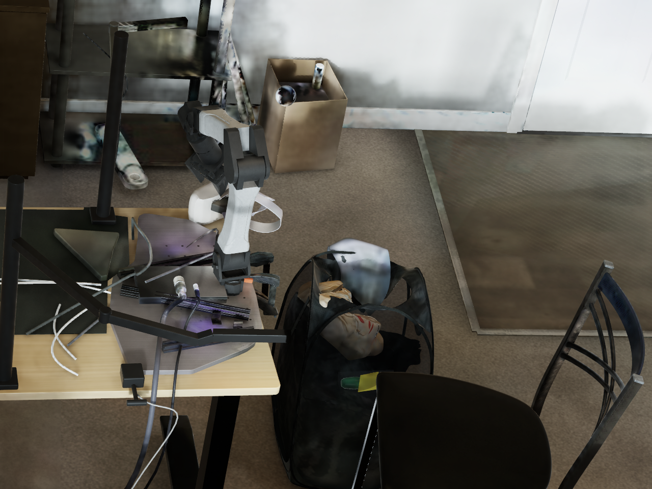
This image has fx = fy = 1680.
Operator: Under 200 centimetres from the camera, the grey triangular slab located at <99, 249>? Answer yes or no.
Robot: no
Operator: If you stretched a string from the open carton located at <304, 143> straight to the spot at <60, 270>, how long would it be? No need to be exact. Don't use digits.
Robot: two hundred sixty-five centimetres
Operator: From where the camera is, is the open carton located at <304, 143> the more distant one compared to the black chair located at <412, 409>? Answer yes or no.
Robot: yes
Operator: At what distance from the camera does the spot at <60, 270> appear? No need to be exact. Don't use digits.
Robot: three hundred thirty-three centimetres
Operator: Which one is more distant from the lens: the spot at <537, 468> or the spot at <151, 131>?
Robot: the spot at <151, 131>
Operator: Could you estimate how far the spot at <243, 14> is from the camera? No need to be exact. Don't use digits.
Robot: five hundred eighty-eight centimetres
Operator: Checking: how far is the spot at <254, 112> from my camera right now? No need to be exact. Don't use digits.
Robot: six hundred thirteen centimetres
